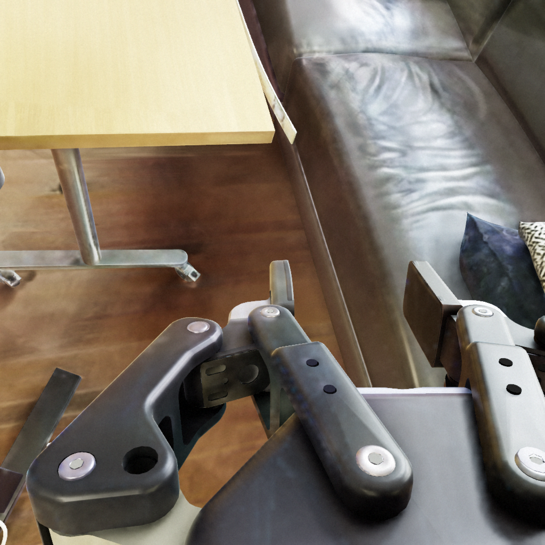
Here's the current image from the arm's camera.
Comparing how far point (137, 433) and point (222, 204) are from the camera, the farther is point (222, 204).
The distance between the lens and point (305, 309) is one hundred fifty-two centimetres.
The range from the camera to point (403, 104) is one hundred thirty-six centimetres.
